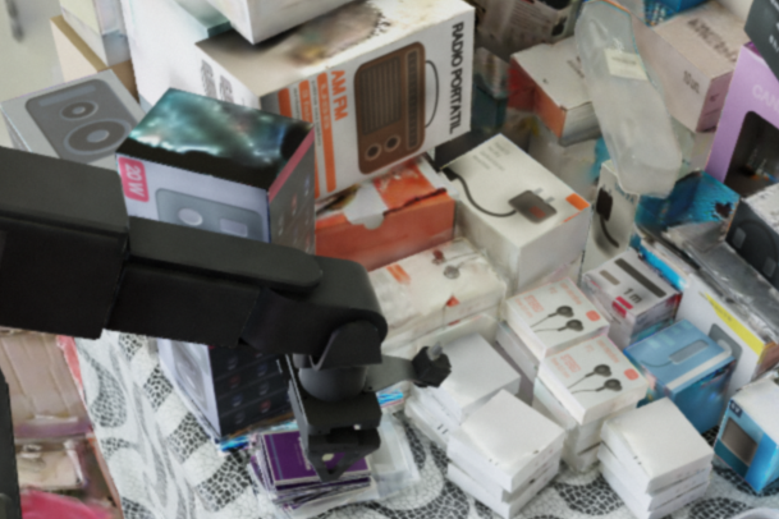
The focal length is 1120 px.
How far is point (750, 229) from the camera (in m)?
1.052
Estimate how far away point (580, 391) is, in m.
1.032
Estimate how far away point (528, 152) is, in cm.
123.4
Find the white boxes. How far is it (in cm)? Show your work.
Position in the image: (667, 441)
Opposite edges: (631, 410), (683, 477)
Span in pixels = sqrt((683 - 631)^2 + (477 - 410)^2) = 85 px
Real span ≈ 7.9 cm
Distance from the camera = focal length * real span / span in pixels = 1120 * 7.9 / 85 = 104.1 cm
